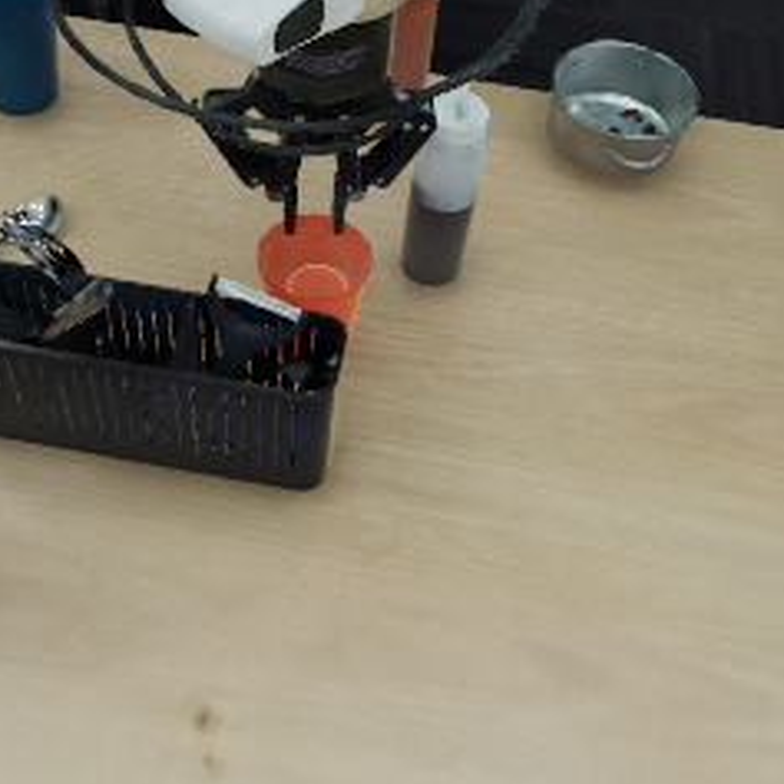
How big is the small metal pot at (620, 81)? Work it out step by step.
Physical span ≈ 12.5 cm
Edges: (545, 109), (697, 109)
Span in pixels = 697 − 545 = 152 px
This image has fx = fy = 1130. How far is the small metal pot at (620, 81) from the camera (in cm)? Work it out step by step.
Depth = focal length × physical span ÷ span in pixels = 1130 × 12.5 ÷ 152 = 92.9 cm
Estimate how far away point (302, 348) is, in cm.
68.7
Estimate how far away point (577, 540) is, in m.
0.703
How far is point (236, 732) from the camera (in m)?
0.612
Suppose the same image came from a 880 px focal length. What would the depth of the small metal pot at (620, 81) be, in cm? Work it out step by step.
Depth = focal length × physical span ÷ span in pixels = 880 × 12.5 ÷ 152 = 72.4 cm
